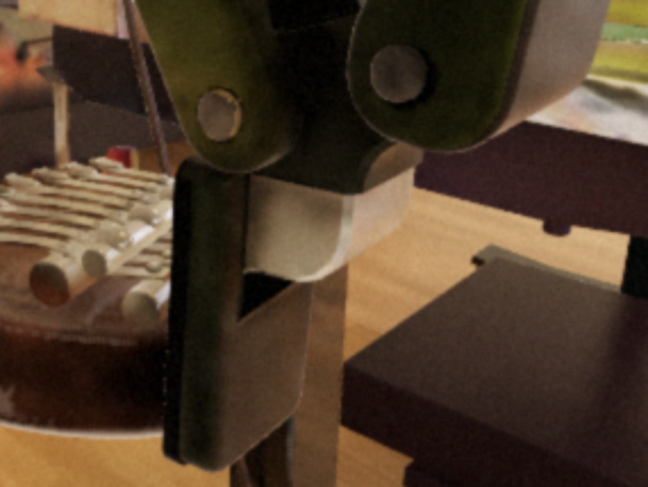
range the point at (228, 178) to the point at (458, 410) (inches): 43.1
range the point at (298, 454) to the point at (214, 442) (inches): 24.5
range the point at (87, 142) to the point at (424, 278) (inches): 32.8
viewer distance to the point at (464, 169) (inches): 21.9
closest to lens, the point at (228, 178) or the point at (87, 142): point at (228, 178)
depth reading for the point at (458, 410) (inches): 45.2
